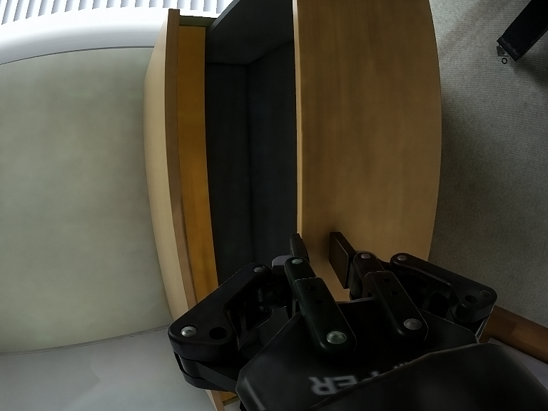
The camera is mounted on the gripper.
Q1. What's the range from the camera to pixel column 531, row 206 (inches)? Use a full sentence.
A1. From the viewpoint of this photo, pixel column 531, row 206 is 17 in away.

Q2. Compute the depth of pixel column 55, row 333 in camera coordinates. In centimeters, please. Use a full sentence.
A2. The range from the camera to pixel column 55, row 333 is 63 cm.

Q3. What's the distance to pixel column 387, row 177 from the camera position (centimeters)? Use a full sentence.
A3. Pixel column 387, row 177 appears at a camera distance of 19 cm.

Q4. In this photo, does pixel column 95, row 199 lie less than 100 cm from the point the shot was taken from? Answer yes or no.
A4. yes

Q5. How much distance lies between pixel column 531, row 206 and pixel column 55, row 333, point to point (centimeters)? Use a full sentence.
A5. distance from pixel column 531, row 206 to pixel column 55, row 333 is roughly 159 cm

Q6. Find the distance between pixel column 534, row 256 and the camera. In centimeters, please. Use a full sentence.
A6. Measured from the camera, pixel column 534, row 256 is 44 cm away.

